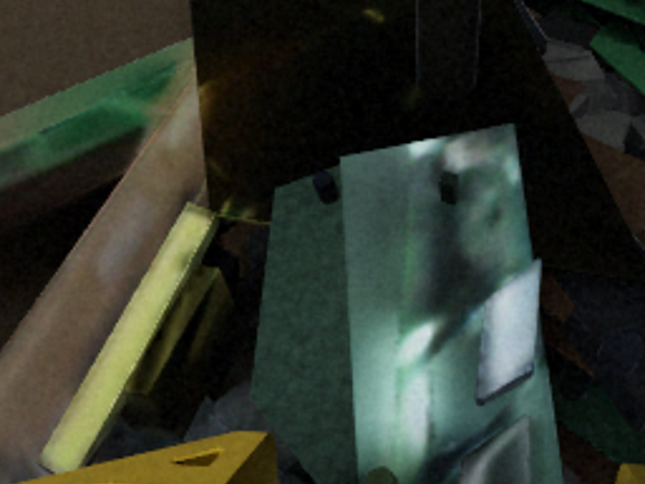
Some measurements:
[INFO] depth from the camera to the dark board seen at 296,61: 22.2 centimetres
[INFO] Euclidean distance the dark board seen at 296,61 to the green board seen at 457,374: 12.8 centimetres
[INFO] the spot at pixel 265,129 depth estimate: 20.7 centimetres
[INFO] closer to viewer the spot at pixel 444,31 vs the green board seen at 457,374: The green board seen at 457,374
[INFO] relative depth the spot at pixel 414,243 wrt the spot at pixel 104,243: -7.1 centimetres
